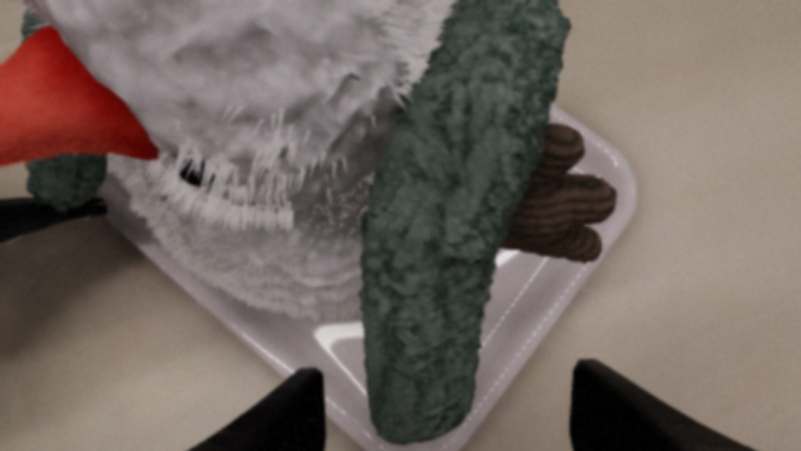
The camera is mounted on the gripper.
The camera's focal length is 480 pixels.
sideways offset the spot at pixel (327, 217) vs gripper
Measure in inches.
left by 1.5
How much should the end effector move right or left, up or down, and forward or back to get to the spot at pixel (748, 153)? Measure in inches.
right by 7.0, then up by 1.9, then forward by 6.8
If we only count the gripper's forward direction, how far is the spot at pixel (327, 217) from the fingertips? Measure in inches. Number only.
1.7
how far in front of the tool tip is the spot at pixel (116, 252), along the approach
Measure in inches. Number only.
5.2
